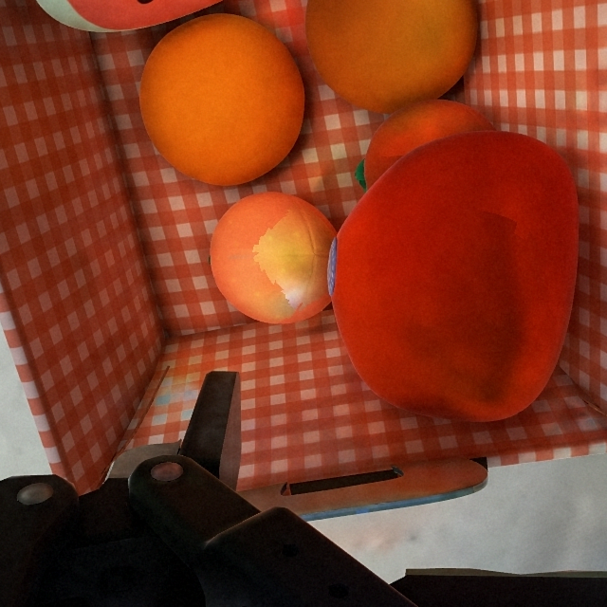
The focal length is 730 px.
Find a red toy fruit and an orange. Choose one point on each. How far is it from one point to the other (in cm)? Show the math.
Red toy fruit: pixel (467, 288), depth ≈ 17.9 cm
Orange: pixel (235, 133), depth ≈ 23.9 cm
Gap across the image ≈ 8.1 cm
Depth gap = 23.9 - 17.9 = 6.0 cm
Straight-line distance = sqrt(gap across the image^2 + depth gap^2) = sqrt(8.1^2 + 6.0^2) = 10.1 cm
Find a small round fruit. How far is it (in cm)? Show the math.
Location: (275, 281)
Edge pixels: (266, 322), (277, 192)
Size in pixels = sqrt((277 - 266)^2 + (322 - 192)^2) = 130 px
True size ≈ 4.4 cm
Depth = focal length * true size / size in pixels = 730 * 4.4 / 130 = 24.7 cm
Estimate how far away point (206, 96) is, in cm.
23.4
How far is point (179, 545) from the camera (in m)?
0.098
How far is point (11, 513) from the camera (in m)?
0.101
